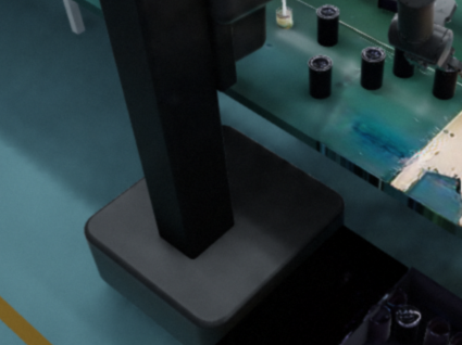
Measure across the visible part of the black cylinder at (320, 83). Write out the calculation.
Physical size ≈ 11.6 cm
Edge pixels: (320, 55), (320, 99)
Apparent size = 99 − 55 = 44 px
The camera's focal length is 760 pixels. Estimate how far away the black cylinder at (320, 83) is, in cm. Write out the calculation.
Depth = focal length × physical size ÷ apparent size = 760 × 11.6 ÷ 44 = 200.4 cm
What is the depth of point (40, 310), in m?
2.42
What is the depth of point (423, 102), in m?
1.99
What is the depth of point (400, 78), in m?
2.05
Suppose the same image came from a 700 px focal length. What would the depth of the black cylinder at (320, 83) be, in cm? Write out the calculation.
Depth = focal length × physical size ÷ apparent size = 700 × 11.6 ÷ 44 = 184.5 cm
